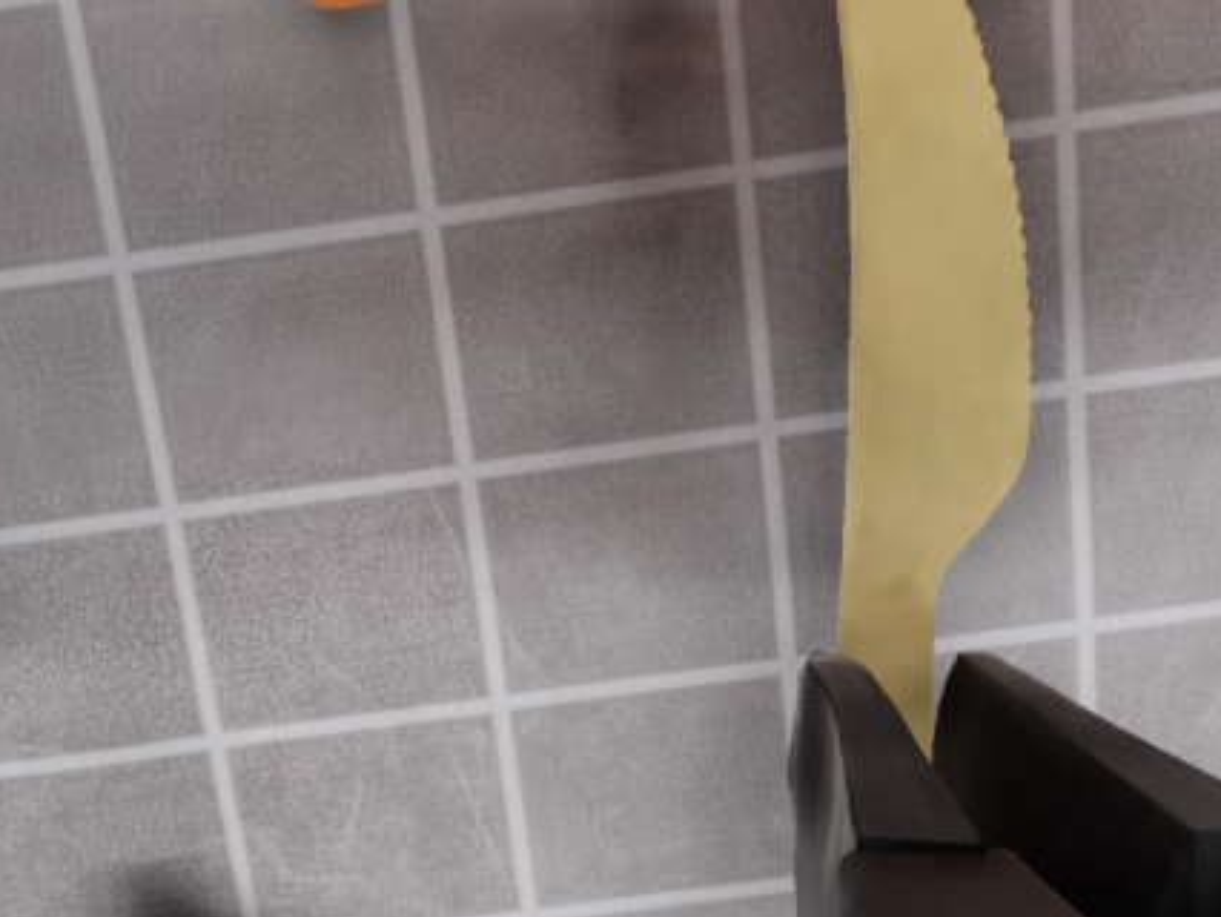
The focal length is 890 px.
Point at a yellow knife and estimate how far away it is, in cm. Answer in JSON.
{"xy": [964, 239], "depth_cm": 10.8}
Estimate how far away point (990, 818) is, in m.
0.102
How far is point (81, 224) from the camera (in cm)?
13.5
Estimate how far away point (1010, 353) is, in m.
0.110
